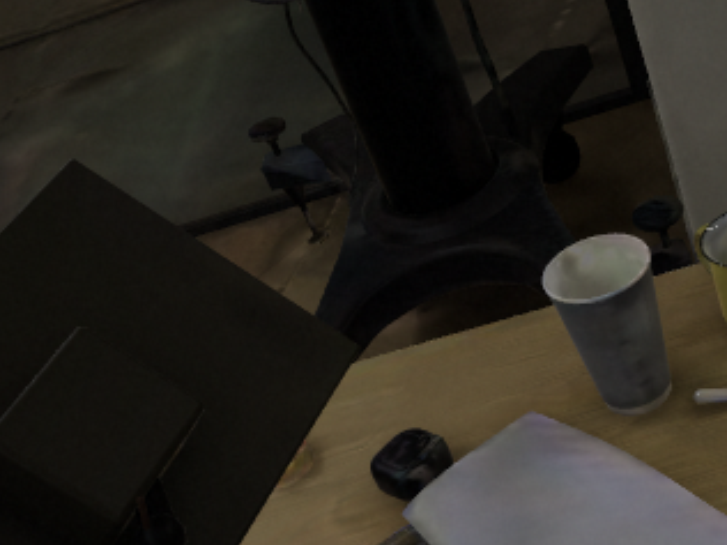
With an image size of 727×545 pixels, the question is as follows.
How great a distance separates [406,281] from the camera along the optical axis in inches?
92.28

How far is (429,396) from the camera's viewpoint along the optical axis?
4.176 feet

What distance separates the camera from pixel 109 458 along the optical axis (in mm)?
698

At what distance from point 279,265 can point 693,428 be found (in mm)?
1994

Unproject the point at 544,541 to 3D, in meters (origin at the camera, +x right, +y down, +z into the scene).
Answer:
(0.138, 0.206, 1.031)

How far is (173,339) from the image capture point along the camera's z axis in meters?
0.81

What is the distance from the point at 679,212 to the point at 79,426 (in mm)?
1537

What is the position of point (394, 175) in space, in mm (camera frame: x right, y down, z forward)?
(56, -167, 2398)

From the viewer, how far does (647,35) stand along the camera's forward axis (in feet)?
6.16

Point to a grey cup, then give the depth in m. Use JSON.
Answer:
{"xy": [622, 359], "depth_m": 1.100}

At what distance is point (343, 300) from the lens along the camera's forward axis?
2329 mm

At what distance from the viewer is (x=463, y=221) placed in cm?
235.9

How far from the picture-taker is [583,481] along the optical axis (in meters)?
1.08
